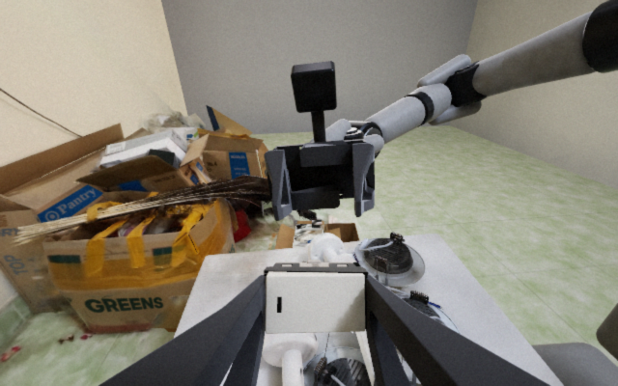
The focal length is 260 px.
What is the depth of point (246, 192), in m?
1.038
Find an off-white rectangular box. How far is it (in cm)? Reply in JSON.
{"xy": [331, 296], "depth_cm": 10.1}
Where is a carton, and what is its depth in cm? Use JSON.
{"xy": [162, 165], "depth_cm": 99.9}
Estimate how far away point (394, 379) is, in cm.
8.5
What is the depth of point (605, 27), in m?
0.307
